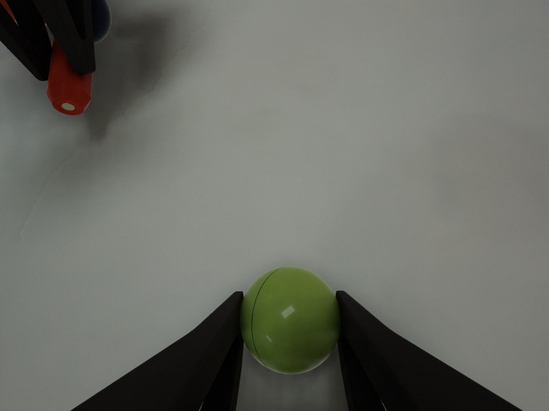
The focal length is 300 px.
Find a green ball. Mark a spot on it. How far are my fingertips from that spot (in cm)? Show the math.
Where the fingertips would meet: at (289, 304), depth: about 11.0 cm
Green ball: at (307, 329), depth: about 8.7 cm
Ahead = object depth - fingertip depth = 8.7 - 11.0 = -2.3 cm
Right of the fingertips: about 0.4 cm
Down from the fingertips: about -0.1 cm
Total distance = sqrt(ahead^2 + right^2 + down^2) = sqrt((-2.3)^2 + 0.4^2 + (-0.1)^2) = 2.3 cm
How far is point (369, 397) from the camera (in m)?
0.085
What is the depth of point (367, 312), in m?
0.084
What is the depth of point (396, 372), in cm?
5.5
